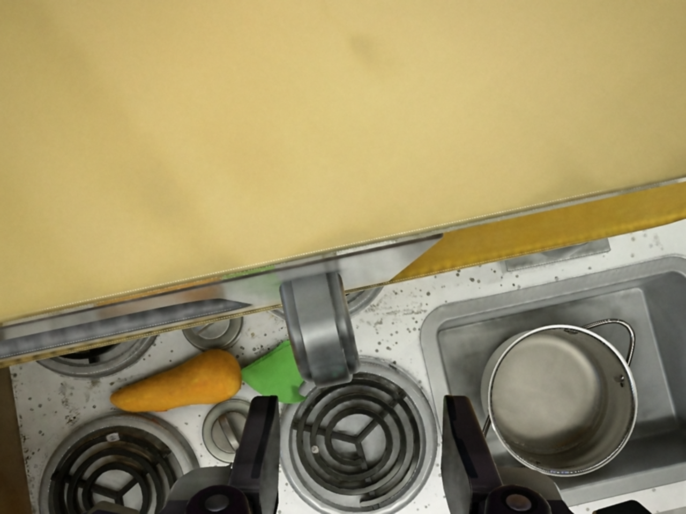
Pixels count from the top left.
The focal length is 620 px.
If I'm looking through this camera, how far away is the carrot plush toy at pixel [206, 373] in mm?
495
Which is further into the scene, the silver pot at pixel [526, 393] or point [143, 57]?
silver pot at pixel [526, 393]
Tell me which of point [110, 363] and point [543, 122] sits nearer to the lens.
point [543, 122]
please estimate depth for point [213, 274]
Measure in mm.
119
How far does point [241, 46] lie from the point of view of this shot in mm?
124
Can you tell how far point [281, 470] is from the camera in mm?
524
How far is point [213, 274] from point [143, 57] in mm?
46
